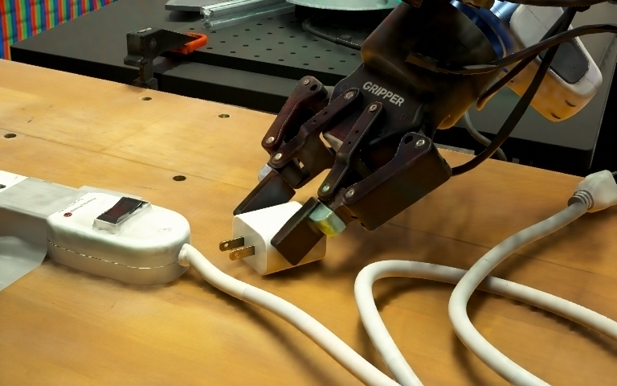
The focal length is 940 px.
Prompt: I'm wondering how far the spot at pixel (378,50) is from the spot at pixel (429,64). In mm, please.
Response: About 37mm

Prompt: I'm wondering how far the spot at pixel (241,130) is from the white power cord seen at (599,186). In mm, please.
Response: About 287mm

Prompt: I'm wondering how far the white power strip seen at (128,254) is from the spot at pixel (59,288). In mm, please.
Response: About 44mm

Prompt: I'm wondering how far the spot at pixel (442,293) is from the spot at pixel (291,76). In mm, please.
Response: About 369mm

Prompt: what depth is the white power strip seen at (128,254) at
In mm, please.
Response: About 530mm

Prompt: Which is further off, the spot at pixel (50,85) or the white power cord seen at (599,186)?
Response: The spot at pixel (50,85)

